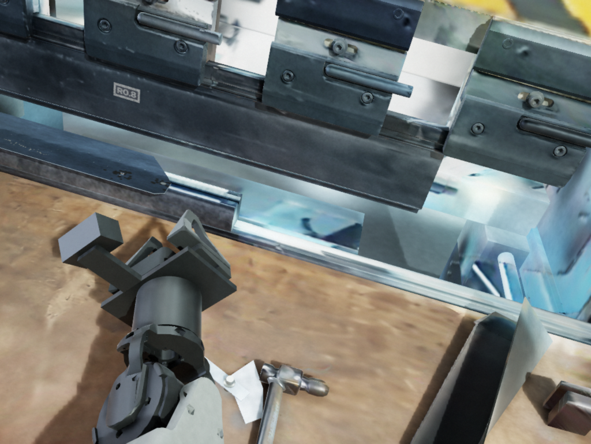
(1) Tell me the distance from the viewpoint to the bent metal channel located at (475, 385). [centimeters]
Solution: 58.4cm
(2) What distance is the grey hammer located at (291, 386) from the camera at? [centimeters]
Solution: 52.5cm
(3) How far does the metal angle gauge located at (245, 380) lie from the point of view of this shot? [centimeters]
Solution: 53.5cm
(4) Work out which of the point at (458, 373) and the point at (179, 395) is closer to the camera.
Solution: the point at (179, 395)
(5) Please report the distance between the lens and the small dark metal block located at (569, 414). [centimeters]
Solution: 55.5cm
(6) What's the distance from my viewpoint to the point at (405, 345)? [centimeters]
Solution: 62.6cm
